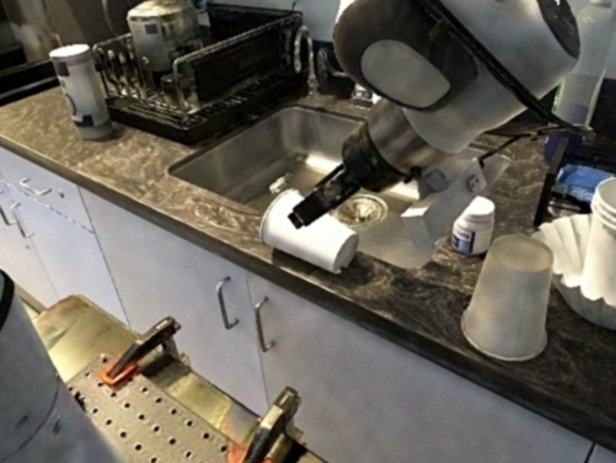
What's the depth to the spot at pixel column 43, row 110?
1211 millimetres

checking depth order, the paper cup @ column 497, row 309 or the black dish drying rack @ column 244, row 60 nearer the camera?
The paper cup

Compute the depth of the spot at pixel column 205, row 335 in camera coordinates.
961 millimetres

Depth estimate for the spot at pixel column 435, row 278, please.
639 millimetres

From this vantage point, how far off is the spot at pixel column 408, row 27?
342 millimetres

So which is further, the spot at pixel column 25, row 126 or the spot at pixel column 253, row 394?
The spot at pixel column 25, row 126

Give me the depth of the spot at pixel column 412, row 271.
653 millimetres

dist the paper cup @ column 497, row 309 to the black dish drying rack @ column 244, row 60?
752 millimetres

